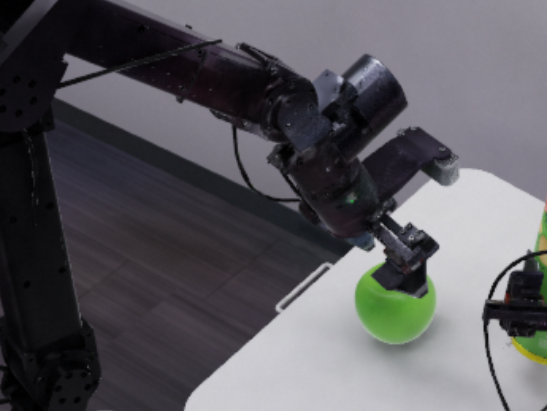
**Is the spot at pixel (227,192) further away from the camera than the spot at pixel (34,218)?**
Yes.

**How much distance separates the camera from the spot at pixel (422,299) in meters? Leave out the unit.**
1.44

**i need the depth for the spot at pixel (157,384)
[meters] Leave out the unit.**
2.46

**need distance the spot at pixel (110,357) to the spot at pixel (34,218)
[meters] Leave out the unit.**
1.42

